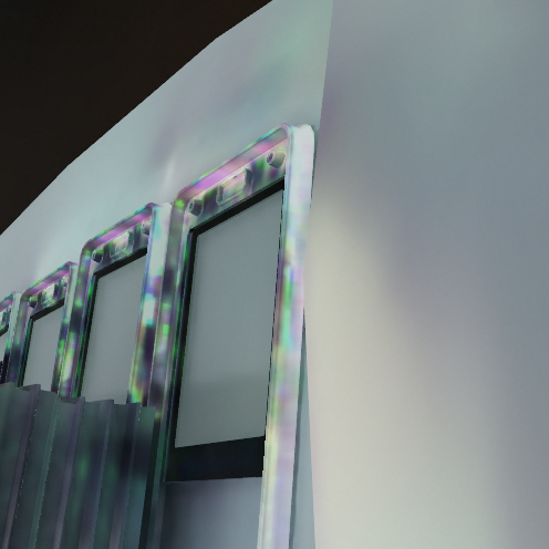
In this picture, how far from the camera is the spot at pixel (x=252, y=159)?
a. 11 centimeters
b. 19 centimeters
b

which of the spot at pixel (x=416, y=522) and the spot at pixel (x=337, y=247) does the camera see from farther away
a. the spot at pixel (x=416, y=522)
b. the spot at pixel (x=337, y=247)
b

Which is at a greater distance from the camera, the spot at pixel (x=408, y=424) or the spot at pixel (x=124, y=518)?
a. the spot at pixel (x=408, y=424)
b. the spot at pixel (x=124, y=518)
b

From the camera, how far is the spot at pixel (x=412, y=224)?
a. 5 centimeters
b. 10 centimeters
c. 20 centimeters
b

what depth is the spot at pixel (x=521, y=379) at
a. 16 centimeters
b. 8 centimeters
b

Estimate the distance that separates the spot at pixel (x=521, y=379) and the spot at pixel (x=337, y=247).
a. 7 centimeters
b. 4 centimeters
b

